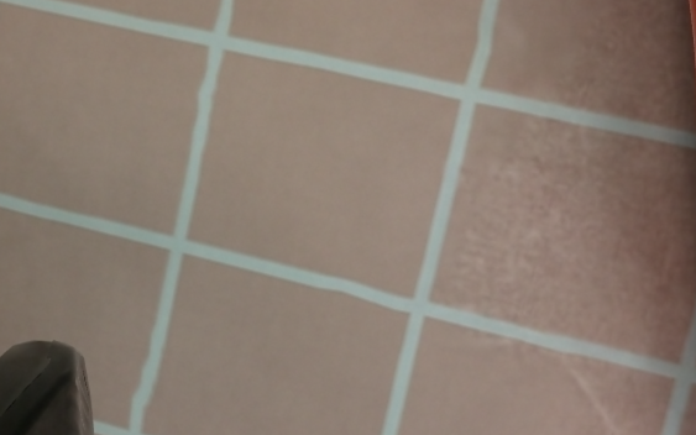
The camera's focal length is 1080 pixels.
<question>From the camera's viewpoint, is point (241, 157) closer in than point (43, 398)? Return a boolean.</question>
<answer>false</answer>
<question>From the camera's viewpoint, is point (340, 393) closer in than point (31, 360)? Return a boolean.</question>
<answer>false</answer>
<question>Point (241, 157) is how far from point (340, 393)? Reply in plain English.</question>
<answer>Between point (340, 393) and point (241, 157), the distance is 4.8 centimeters.</answer>
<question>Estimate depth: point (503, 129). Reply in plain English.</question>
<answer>Measured from the camera, point (503, 129) is 19.3 centimeters away.</answer>
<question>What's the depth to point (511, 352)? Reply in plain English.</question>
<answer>From the viewpoint of this photo, point (511, 352) is 19.3 centimeters away.</answer>
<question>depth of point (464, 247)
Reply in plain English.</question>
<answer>Judging by eye, point (464, 247) is 19.5 centimeters from the camera.</answer>
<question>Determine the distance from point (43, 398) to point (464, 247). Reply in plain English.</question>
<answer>The actual distance between point (43, 398) and point (464, 247) is close to 12.5 centimeters.</answer>
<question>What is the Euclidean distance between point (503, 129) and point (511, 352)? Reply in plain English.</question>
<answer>The real-world distance between point (503, 129) and point (511, 352) is approximately 4.0 centimeters.</answer>
